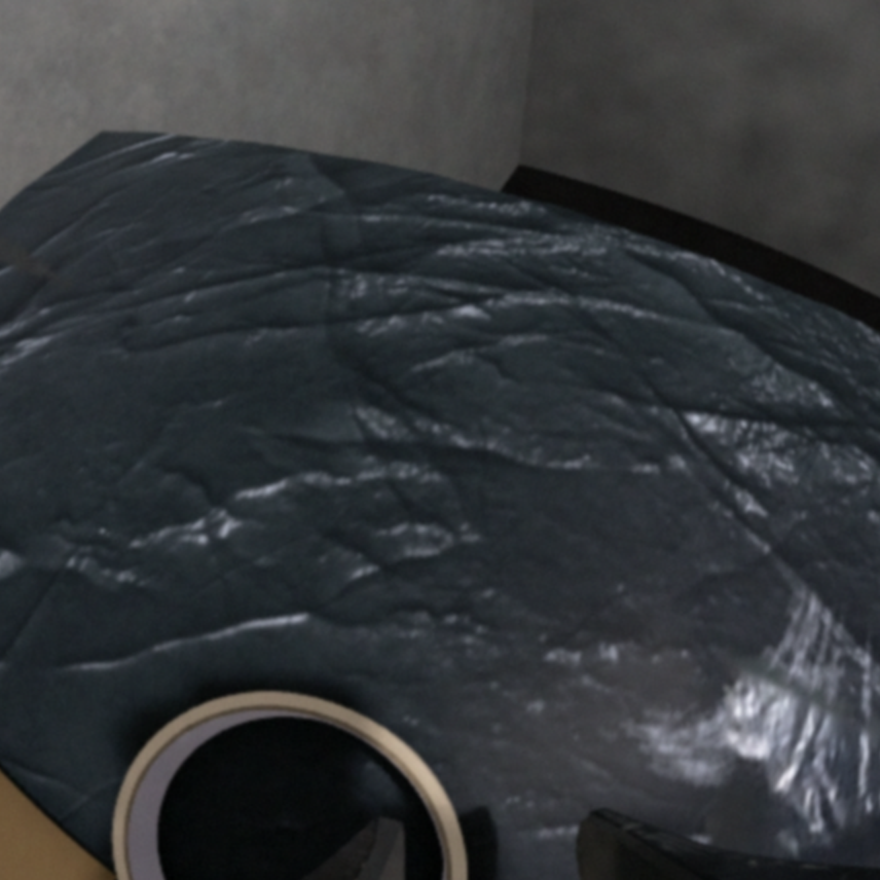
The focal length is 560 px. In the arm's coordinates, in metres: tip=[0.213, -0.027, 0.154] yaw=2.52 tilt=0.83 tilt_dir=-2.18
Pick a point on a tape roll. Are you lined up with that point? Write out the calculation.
Tape roll: pixel (143, 851)
Spot straight below the gripper: (471, 792)
Error right in the picture ~ -0.088 m
Error up in the picture ~ -0.026 m
Picture right, in the arm's axes = (cos(yaw), sin(yaw)) = (cos(2.52), sin(2.52)) = (-0.813, 0.582)
Picture up, in the arm's axes = (-sin(yaw), cos(yaw)) = (-0.582, -0.813)
Move = error right * picture right + error up * picture up = -0.088 * (-0.813, 0.582) + (-0.026) * (-0.582, -0.813) = (0.087, -0.030) m
Goal = tip + move = (0.213, -0.027) + (0.087, -0.030) = (0.300, -0.057) m
Length of the move = sqrt(0.087**2 + (-0.030)**2) = 0.092 m
Lined up (within 0.02 m)? 0.092 >= 0.02, so no
